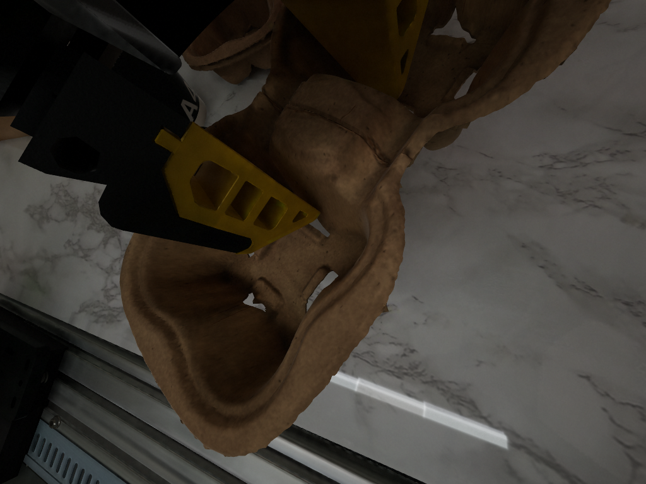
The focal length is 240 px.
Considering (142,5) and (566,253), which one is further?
(566,253)

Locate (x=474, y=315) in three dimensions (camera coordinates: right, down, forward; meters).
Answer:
(0.098, 0.047, 0.158)

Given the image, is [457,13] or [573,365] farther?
[573,365]

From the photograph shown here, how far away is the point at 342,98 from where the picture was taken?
0.260 feet

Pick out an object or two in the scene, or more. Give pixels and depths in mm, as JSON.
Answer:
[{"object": "brown cardboard cup carrier", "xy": [234, 74], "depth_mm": 244}]

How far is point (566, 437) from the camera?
0.134m

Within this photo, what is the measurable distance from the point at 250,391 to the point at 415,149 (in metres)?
0.089

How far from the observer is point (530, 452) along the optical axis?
0.450 feet

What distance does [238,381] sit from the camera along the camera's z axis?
0.084 metres

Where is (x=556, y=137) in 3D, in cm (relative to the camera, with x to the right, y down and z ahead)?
(15.6, -7.0, 16.3)

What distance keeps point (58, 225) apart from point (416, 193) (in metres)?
0.426

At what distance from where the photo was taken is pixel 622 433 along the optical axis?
0.128 metres

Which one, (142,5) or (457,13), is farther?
(457,13)

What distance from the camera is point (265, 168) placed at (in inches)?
4.65

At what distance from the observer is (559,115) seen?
0.542 feet

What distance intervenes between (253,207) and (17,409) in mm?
357

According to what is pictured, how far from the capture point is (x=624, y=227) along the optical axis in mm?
144

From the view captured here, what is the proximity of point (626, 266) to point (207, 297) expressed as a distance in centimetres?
23.0
